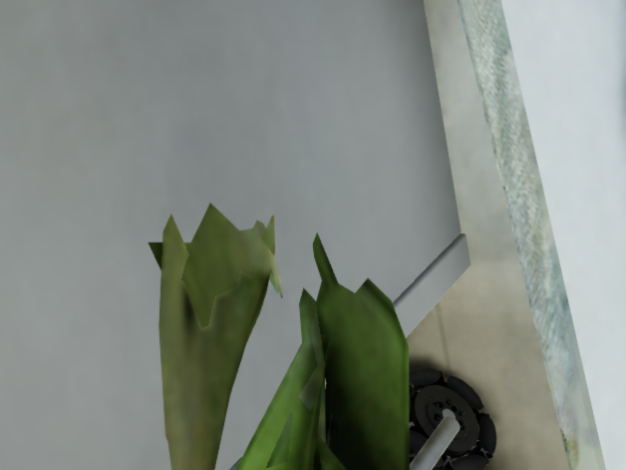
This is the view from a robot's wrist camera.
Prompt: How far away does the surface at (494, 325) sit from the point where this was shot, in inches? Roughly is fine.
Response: 37 in.

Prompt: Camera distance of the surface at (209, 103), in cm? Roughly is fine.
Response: 56 cm.

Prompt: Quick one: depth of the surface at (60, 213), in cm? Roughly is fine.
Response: 45 cm.

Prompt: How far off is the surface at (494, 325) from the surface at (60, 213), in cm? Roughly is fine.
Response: 61 cm.

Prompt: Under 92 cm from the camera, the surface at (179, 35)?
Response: Yes.

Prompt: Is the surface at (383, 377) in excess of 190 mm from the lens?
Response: No.

